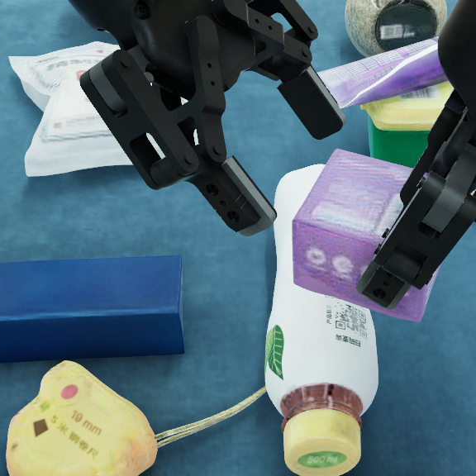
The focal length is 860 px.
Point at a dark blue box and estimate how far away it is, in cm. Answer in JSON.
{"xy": [7, 309], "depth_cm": 51.1}
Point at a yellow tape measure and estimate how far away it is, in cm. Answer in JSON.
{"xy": [69, 430], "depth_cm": 44.9}
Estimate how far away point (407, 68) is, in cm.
63.4
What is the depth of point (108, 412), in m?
0.458
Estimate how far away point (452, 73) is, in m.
0.342
